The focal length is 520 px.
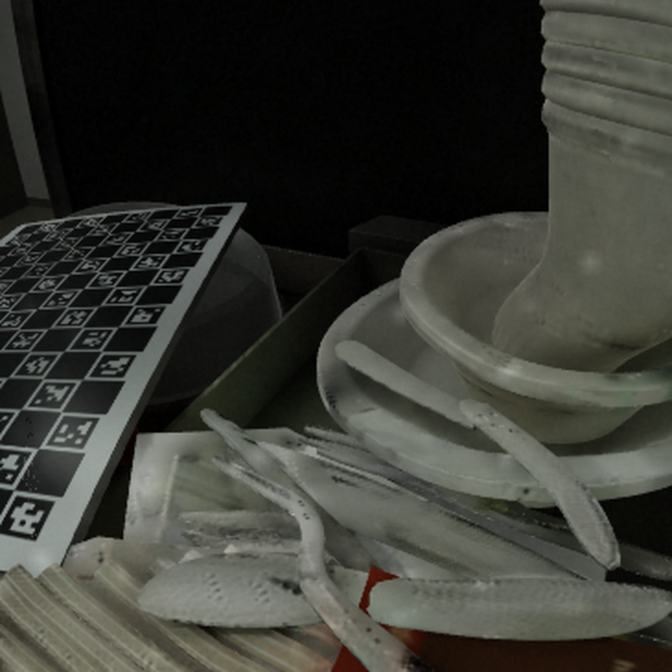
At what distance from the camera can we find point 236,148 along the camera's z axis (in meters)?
0.402

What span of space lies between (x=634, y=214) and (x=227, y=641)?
0.520 feet

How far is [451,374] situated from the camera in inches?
9.37

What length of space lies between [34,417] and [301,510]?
0.374ft

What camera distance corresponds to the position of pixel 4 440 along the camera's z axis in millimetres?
162

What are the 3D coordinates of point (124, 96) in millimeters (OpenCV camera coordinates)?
(-190, -224, 421)

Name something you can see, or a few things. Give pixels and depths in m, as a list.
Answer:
- plastic knife [481,417]: 0.151 m
- large black panel [50,159]: 0.508 m
- plastic utensil [435,531]: 0.140 m

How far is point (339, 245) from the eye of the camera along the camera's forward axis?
40.9cm

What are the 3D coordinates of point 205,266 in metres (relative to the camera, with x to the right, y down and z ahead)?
(-0.070, -0.038, 0.274)

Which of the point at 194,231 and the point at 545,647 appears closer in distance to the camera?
the point at 545,647

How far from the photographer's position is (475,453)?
0.479 ft

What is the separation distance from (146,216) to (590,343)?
0.302 meters

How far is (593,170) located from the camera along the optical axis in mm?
140

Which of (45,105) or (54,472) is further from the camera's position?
(45,105)

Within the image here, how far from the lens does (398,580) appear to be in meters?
0.110

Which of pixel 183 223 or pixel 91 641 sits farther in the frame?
pixel 183 223

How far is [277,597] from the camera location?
10.7 centimetres

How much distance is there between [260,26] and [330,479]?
1.080 feet
